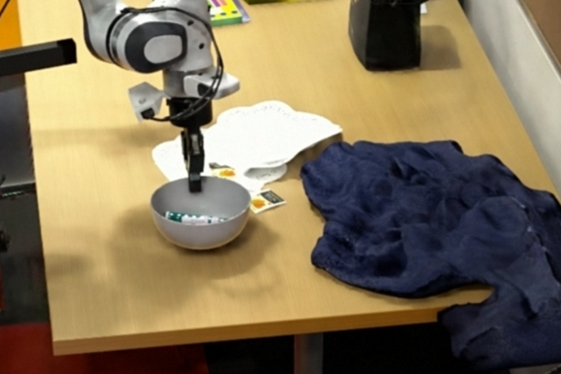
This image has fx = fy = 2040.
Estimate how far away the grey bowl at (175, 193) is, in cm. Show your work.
Real span: about 16.3 cm
Edge pixels: (151, 212), (249, 212)
Span in the image = 249 - 151 = 98 px
Distance = focal length * real span / span in the image = 2040 * 16.3 / 98 = 339.3 cm
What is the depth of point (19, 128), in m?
4.439
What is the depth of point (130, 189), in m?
3.626
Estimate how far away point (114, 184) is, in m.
3.640
